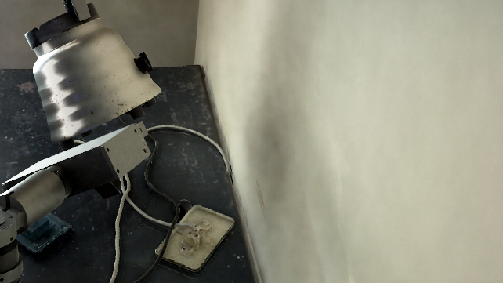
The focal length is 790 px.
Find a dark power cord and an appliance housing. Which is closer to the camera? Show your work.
Dark power cord: pixel (164, 195), depth ≈ 123.2 cm
Appliance housing: pixel (84, 89), depth ≈ 111.0 cm
Comparison: 111.0 < 123.2
Answer: appliance housing
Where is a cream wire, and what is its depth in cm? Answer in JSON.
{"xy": [121, 203], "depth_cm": 121.9}
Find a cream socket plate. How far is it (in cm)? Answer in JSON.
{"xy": [211, 222], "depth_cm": 120.1}
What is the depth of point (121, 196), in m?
1.243
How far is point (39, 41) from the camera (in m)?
1.135
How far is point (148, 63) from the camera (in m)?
1.168
